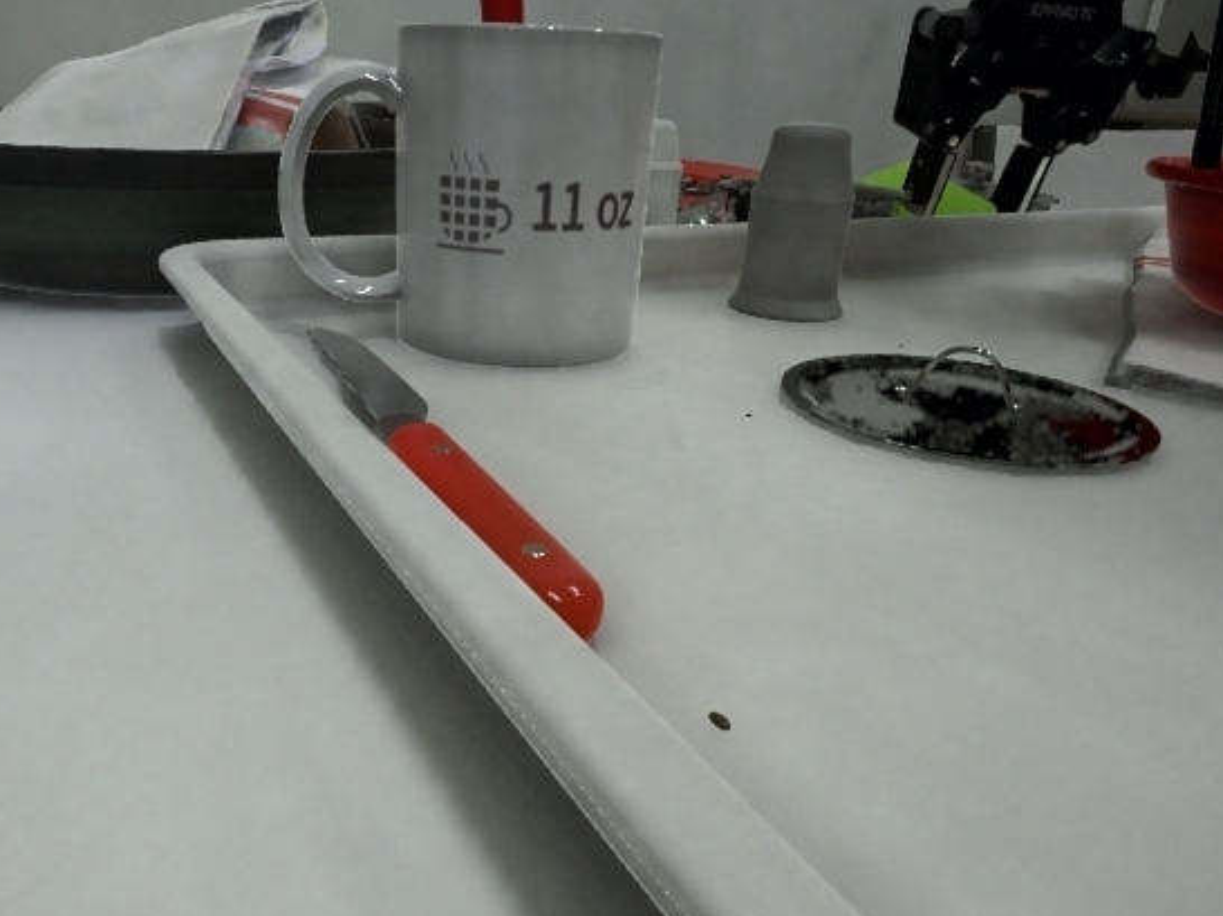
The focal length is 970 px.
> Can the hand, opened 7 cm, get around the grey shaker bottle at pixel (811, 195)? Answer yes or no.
Yes
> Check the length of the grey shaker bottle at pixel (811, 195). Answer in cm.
5.7 cm
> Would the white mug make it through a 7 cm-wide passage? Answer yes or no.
No
